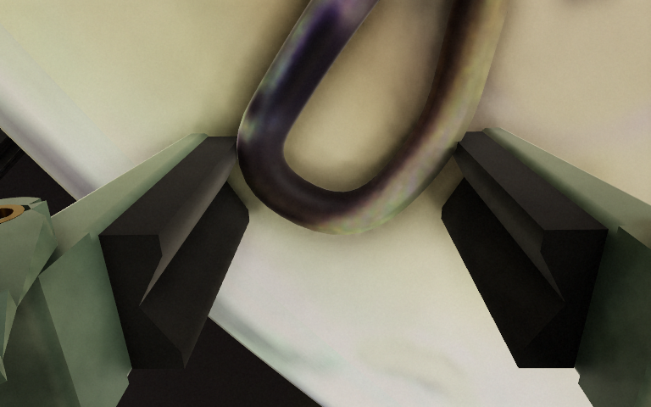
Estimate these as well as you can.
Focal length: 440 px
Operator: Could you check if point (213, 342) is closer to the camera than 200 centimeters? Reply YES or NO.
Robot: YES.
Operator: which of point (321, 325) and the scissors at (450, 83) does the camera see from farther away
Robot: Point (321, 325).
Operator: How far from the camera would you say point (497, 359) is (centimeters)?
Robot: Approx. 12.8 centimeters.
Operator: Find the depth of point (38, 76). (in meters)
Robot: Approx. 0.095 meters.
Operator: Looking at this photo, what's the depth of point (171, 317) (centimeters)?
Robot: Approx. 6.2 centimeters.
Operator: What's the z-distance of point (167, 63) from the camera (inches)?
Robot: Approx. 3.7 inches.
